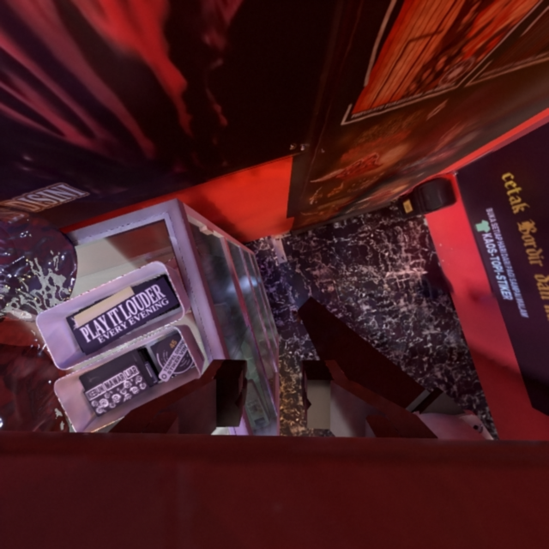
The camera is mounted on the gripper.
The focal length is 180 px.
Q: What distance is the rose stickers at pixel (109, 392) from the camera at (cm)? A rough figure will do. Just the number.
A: 27
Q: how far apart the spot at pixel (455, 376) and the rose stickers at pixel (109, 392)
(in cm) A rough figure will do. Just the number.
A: 189
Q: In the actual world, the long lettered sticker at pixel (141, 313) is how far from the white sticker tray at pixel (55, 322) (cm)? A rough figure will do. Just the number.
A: 12
